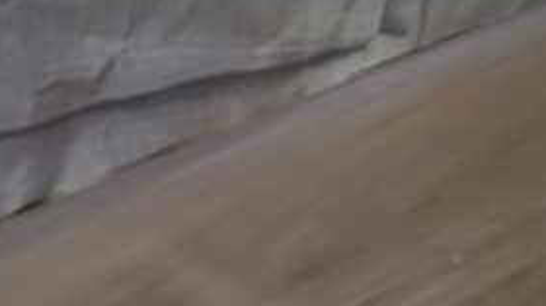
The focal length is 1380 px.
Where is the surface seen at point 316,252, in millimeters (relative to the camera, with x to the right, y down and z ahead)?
(15, 35, 484)

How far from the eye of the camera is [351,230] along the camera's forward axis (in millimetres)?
495

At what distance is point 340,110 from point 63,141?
0.121m

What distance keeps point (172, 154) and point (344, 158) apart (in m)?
0.066

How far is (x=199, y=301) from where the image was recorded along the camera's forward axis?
0.461 meters

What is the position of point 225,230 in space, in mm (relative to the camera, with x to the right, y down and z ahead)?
(-17, 28, 494)

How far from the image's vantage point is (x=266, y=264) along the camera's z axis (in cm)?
47.8

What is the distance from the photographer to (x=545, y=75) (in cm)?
58.9

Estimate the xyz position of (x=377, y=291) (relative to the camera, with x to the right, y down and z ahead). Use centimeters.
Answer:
(3.5, 4.7, 46.6)

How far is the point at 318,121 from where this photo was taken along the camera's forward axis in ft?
1.826

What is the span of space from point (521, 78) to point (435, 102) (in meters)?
0.043

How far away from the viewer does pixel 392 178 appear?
52.3cm

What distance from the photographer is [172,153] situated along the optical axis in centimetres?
53.7

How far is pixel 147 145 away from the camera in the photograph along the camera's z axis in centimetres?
53.0

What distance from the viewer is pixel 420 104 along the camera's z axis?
0.568 metres
